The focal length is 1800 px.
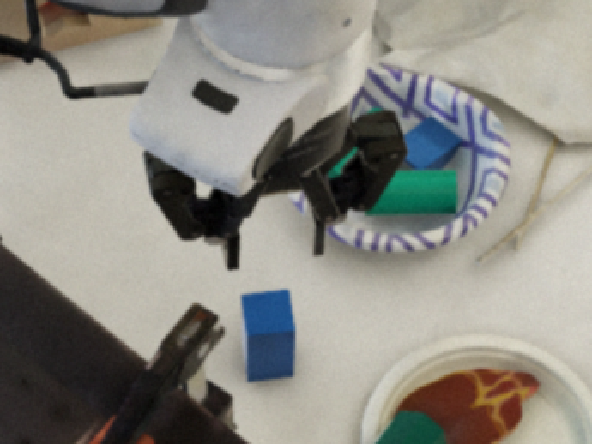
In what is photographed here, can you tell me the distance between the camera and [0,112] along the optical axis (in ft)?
4.025

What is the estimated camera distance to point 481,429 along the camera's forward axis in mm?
1079

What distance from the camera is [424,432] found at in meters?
1.048

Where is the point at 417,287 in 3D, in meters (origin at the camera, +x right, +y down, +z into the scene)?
(0.078, 0.042, 1.153)

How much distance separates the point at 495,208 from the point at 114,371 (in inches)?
13.23

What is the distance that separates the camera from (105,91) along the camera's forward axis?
34.54 inches

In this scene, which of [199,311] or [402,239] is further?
[402,239]

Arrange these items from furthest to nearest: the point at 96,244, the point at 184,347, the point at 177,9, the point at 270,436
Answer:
the point at 96,244 > the point at 270,436 > the point at 184,347 > the point at 177,9

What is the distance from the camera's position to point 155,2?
0.780m

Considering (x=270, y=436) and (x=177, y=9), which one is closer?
(x=177, y=9)

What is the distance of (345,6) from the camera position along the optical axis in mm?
803

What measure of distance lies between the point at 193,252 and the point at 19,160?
0.138 m

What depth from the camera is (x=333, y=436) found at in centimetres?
109.4

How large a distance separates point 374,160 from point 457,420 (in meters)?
0.206

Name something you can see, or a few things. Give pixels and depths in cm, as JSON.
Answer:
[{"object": "crumpled grey sheet", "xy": [500, 28], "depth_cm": 125.3}, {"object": "green block", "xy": [421, 436], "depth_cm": 104.4}]

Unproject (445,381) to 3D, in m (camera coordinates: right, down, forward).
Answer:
(0.091, 0.097, 1.092)

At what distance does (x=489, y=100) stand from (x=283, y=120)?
0.436m

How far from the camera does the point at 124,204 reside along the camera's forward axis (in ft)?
3.892
